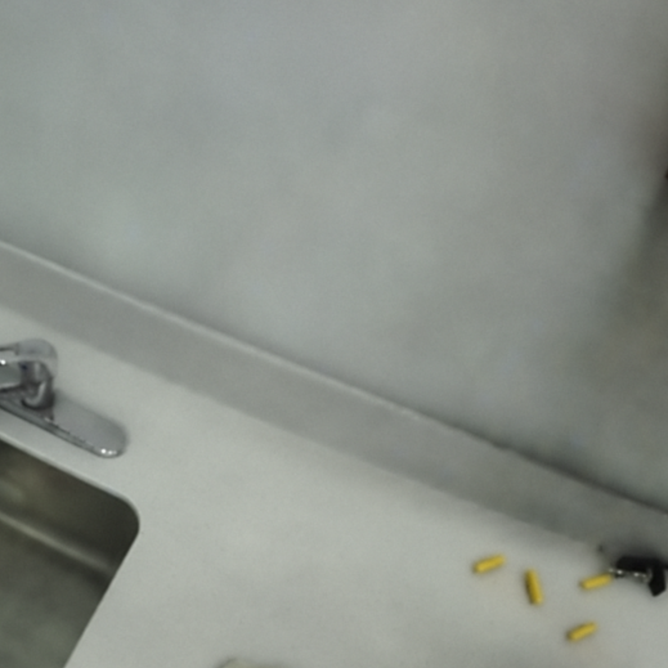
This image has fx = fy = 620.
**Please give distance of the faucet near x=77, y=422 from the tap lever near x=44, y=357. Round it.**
~4 in

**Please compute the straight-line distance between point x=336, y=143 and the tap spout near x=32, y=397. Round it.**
~18 in

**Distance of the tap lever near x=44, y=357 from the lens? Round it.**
~24 in

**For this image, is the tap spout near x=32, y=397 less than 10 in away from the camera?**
no

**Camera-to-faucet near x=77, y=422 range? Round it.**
~26 in

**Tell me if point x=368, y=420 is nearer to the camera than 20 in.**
no

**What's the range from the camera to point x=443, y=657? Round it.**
~24 in

